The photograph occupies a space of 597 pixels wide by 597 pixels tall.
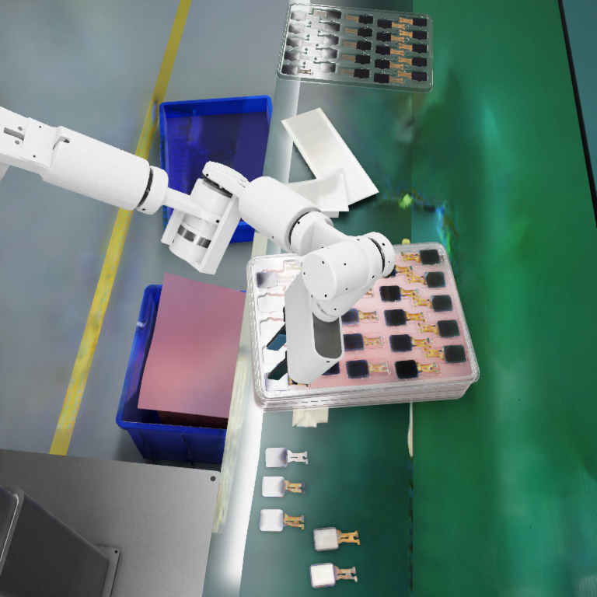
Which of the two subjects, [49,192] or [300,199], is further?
[49,192]

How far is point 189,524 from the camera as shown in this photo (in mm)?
1506

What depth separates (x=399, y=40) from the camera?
5.534 feet

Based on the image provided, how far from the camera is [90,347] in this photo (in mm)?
2040

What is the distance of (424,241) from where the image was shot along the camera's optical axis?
1370 millimetres

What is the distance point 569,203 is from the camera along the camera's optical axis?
143.4 cm

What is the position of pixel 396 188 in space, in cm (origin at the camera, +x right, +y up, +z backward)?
(21.6, 24.2, -144.1)

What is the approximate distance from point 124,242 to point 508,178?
1.323 metres

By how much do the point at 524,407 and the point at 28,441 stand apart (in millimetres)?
1389

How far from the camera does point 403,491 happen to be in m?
1.102

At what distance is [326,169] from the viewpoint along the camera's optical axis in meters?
1.439

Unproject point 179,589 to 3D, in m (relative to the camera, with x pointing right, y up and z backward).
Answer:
(-0.259, -0.637, -1.436)

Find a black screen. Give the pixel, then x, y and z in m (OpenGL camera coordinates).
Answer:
[356,317], at (0.105, -0.035, -1.190)

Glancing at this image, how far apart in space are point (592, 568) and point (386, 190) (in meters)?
0.822

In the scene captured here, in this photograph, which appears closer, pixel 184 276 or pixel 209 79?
pixel 184 276

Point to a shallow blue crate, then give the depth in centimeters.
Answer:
[190, 107], 245.9 centimeters

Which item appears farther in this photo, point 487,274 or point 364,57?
point 364,57

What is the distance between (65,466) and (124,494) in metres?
0.163

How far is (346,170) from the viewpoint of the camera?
143.8 centimetres
